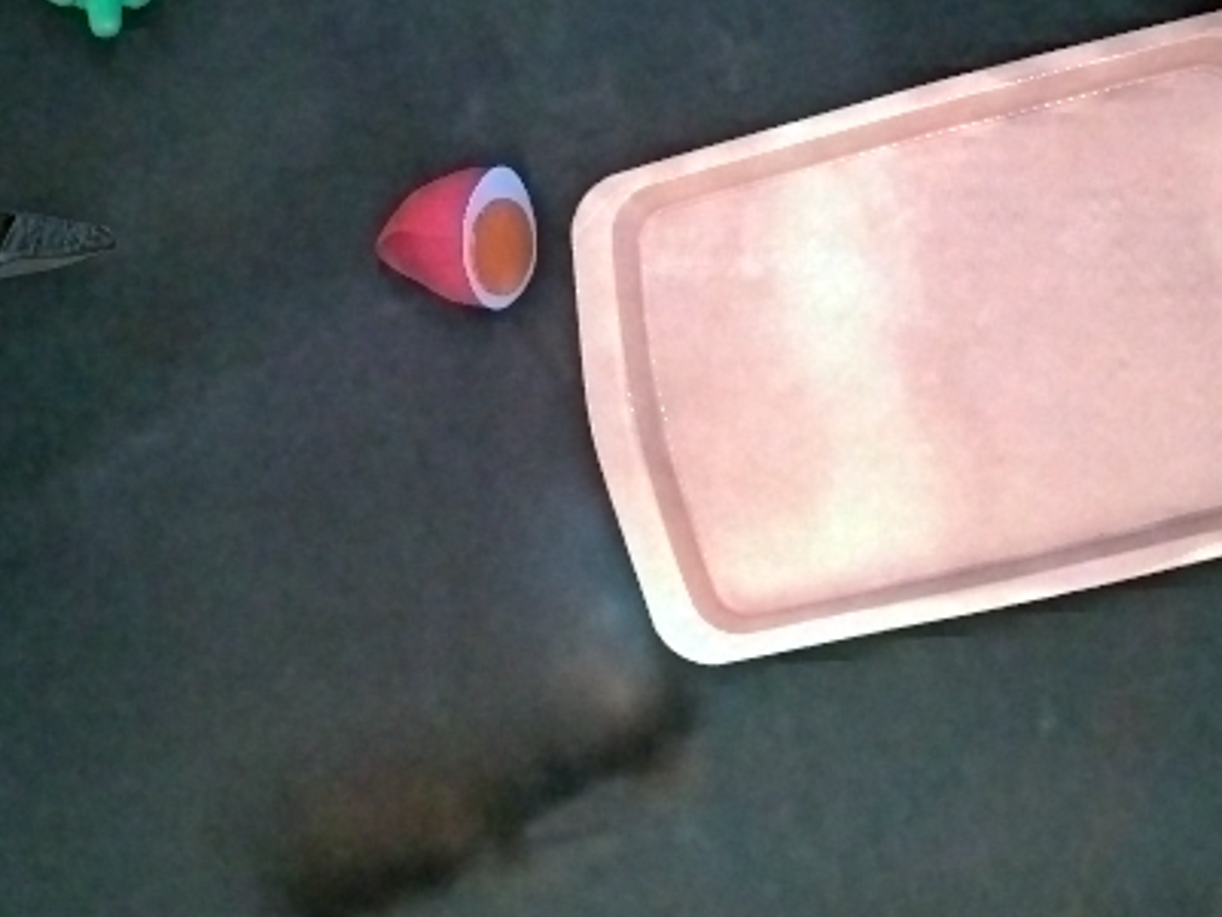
Is the red fruit small enough across to fit a 0.08m opening?
[a] No
[b] Yes
[b]
What's the range from the camera to the rectangular tray?
[a] 0.218m
[b] 0.504m
[c] 0.766m
[d] 0.331m
[b]
So how far away from us is the red fruit in this picture?
[a] 4.090m
[b] 0.517m
[c] 2.053m
[d] 1.031m
[b]
